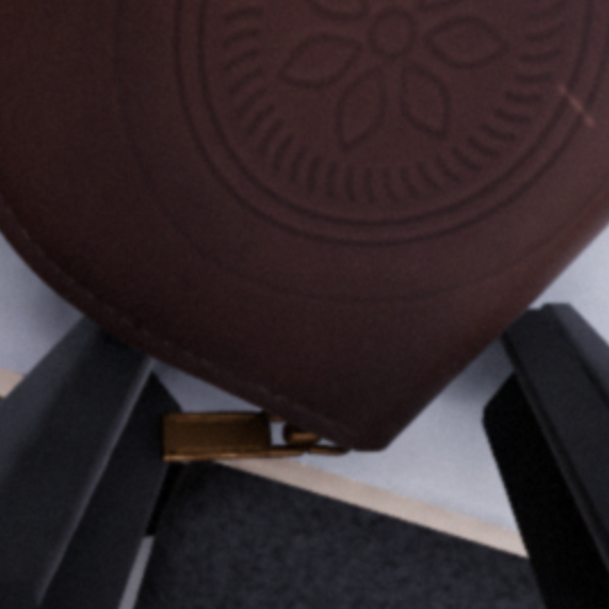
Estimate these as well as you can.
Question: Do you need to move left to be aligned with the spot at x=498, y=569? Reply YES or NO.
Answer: NO

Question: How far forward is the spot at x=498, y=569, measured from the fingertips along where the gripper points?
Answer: 178 mm

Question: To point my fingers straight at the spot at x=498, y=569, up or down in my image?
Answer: down

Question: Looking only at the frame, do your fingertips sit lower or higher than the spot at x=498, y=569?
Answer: higher

